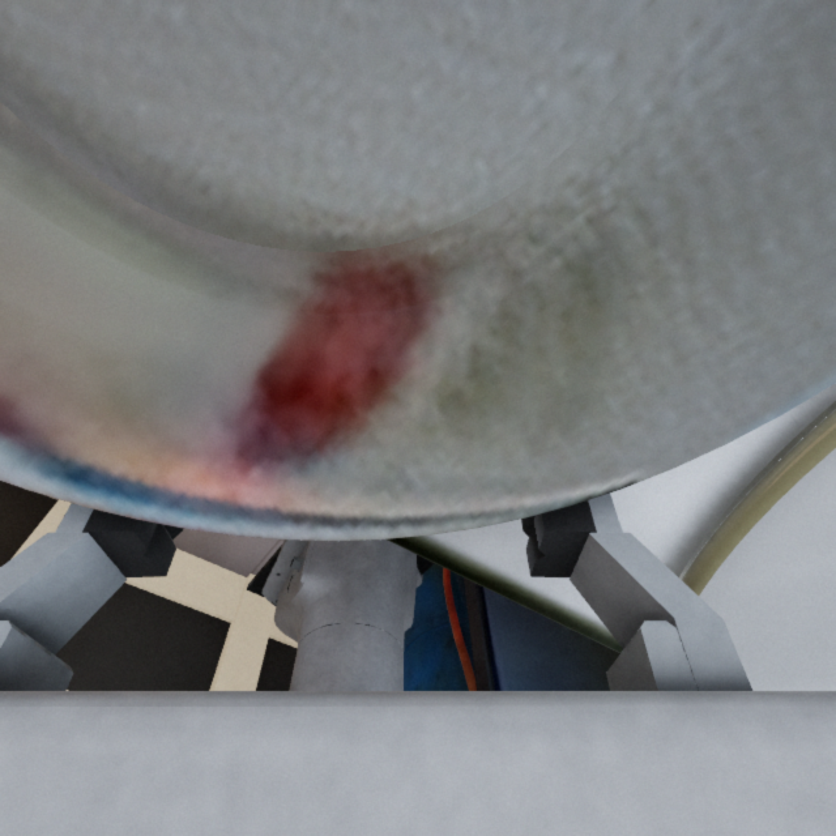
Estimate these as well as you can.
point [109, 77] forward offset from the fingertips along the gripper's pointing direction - 1.1 centimeters
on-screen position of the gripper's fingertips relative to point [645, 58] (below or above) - Below
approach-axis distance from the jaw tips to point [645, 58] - 1.3 centimeters
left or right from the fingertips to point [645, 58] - Right
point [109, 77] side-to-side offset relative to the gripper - Left 2.7 centimeters
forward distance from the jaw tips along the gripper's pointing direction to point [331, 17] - 1.3 centimeters
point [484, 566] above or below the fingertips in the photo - Below
